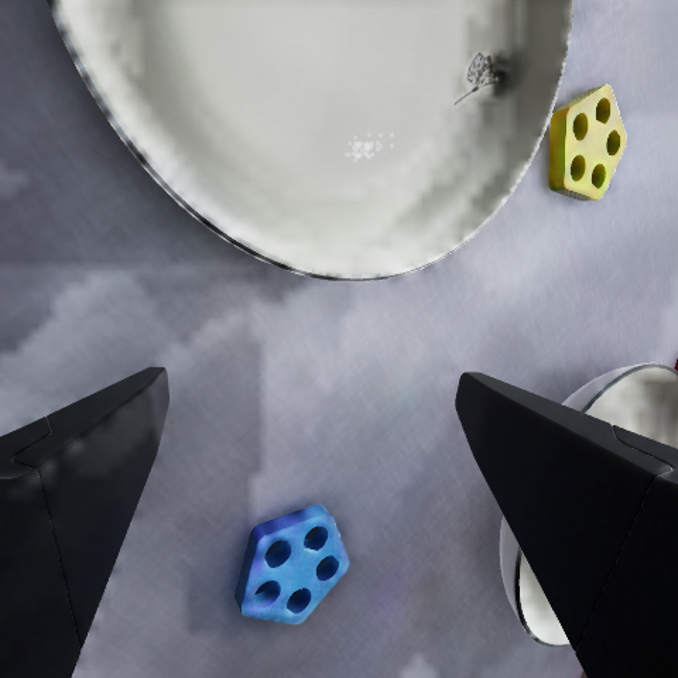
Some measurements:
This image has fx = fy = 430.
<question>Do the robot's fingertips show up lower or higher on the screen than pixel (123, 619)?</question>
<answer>The robot's fingertips are higher in the photo.</answer>
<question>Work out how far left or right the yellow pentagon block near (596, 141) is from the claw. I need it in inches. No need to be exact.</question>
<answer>Laterally, the yellow pentagon block near (596, 141) lies away from the gripper tips by 6 inches right.</answer>
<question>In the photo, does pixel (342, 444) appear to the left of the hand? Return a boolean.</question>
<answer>False</answer>
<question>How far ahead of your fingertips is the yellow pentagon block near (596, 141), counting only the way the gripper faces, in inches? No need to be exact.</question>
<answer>Projected onto the approach axis, the distance from the fingertips to the yellow pentagon block near (596, 141) comes to 5 inches.</answer>
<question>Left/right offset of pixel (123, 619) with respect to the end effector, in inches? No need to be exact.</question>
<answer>I need to move sideways to line up with pixel (123, 619), and the move is 3 inches left.</answer>
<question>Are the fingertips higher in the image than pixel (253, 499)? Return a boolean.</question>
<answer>True.</answer>
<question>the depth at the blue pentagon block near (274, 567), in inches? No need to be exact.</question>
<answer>The range from the camera to the blue pentagon block near (274, 567) is 7 inches.</answer>
